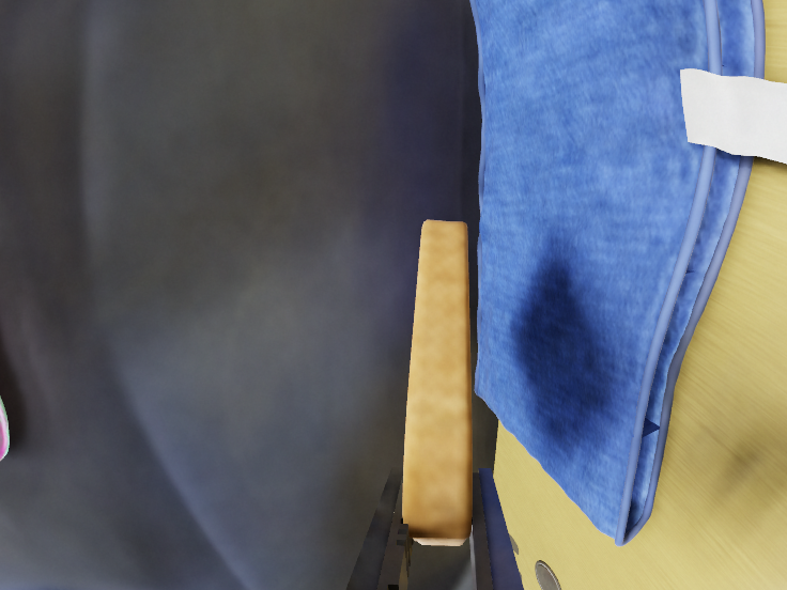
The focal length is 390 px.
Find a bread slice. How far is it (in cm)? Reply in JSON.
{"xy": [442, 492], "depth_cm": 8.4}
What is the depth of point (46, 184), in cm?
10.6
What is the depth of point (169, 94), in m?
0.15
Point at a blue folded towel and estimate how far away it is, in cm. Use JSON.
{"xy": [608, 320], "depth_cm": 18.2}
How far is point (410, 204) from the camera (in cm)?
30.4
